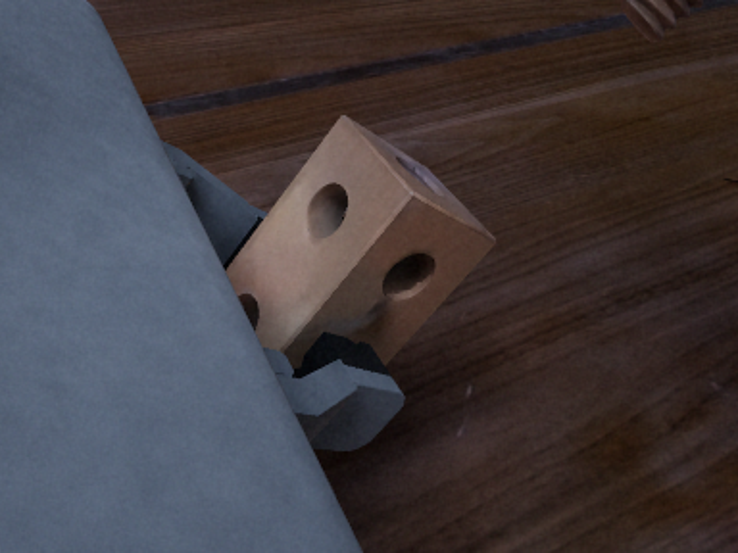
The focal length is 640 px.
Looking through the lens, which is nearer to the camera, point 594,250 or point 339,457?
point 339,457

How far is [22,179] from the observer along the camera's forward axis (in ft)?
0.263

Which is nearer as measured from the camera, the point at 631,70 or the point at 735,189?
the point at 735,189

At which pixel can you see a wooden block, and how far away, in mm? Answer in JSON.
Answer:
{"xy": [393, 231], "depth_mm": 116}

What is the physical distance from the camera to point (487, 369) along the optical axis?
24.2 centimetres

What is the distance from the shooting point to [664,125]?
0.387 metres

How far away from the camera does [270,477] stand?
6.6 cm

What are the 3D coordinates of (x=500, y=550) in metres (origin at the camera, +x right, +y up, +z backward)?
(0.039, -0.082, -0.192)

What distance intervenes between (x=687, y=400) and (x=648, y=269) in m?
0.072

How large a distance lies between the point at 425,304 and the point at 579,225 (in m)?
0.199

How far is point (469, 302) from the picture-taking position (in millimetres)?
268

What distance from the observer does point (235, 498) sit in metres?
0.060

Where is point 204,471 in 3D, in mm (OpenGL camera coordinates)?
(-16, -19, -61)

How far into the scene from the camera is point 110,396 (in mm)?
61

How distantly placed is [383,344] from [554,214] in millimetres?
204

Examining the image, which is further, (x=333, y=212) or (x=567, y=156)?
(x=567, y=156)

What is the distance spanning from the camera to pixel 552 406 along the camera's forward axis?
0.760ft

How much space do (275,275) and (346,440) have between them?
0.119 feet
